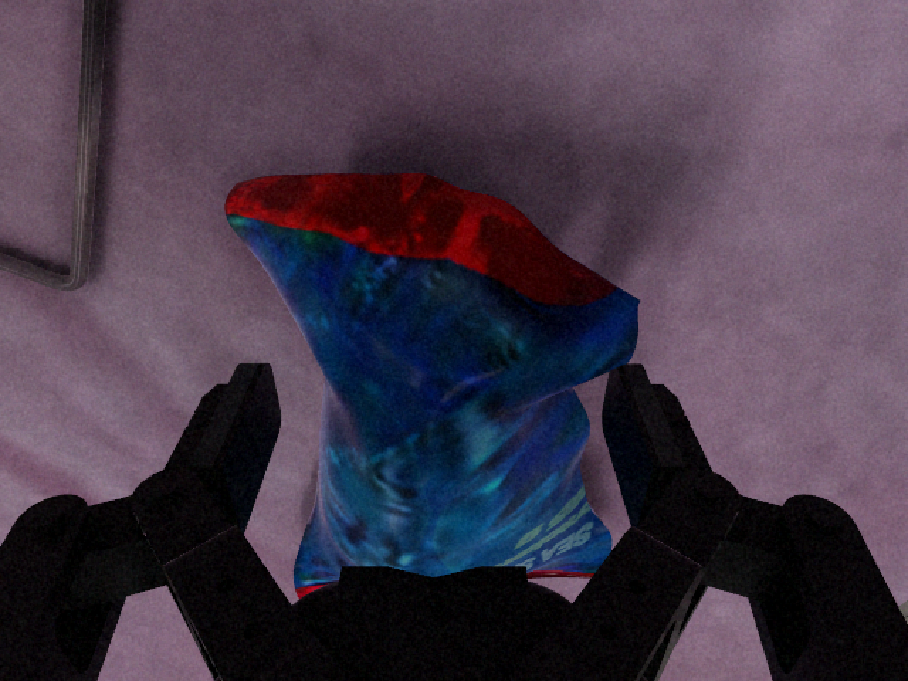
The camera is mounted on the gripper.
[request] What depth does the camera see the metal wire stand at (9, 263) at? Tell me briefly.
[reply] Roughly 17.0 cm from the viewpoint.
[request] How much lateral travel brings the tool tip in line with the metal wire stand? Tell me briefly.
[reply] Close to 12.2 cm to the left.
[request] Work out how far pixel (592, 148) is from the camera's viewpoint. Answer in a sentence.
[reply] It's roughly 15.6 cm from the lens.
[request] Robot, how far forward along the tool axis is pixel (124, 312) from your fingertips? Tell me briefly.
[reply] 3.0 cm.
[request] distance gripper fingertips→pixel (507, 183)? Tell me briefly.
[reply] Something like 5.4 cm.
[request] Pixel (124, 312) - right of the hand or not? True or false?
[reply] false
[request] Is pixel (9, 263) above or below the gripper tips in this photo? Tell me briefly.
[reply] Pixel (9, 263) appears above the gripper tips in the photo.
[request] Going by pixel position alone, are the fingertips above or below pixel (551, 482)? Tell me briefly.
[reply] In the picture, the fingertips are above pixel (551, 482).
